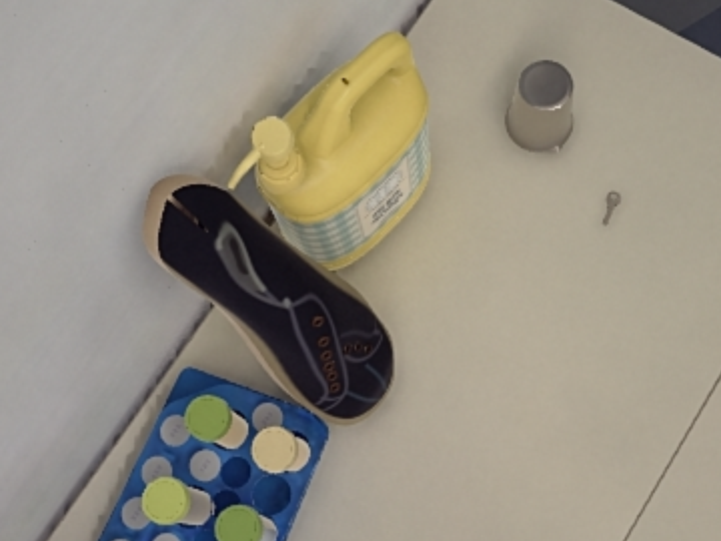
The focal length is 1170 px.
<question>Calculate the distance from the surface at <501, 235> to the silver metal cup at <537, 101>.</question>
<answer>Estimated: 4.9 in.</answer>
<question>Where along the depth axis is the silver metal cup at <537, 101>, counting from the camera?</question>
<answer>Roughly 37.8 in from the viewpoint.</answer>
<question>How far does the camera sit from the yellow detergent bottle at <343, 145>?</question>
<answer>Maybe 33.4 in.</answer>
<question>Measure how far the yellow detergent bottle at <343, 145> and the surface at <567, 245> are from each other.</question>
<answer>The distance is about 10.2 in.</answer>
<question>Looking at this photo, what's the depth of the surface at <501, 235>?</question>
<answer>I'd estimate 39.9 in.</answer>
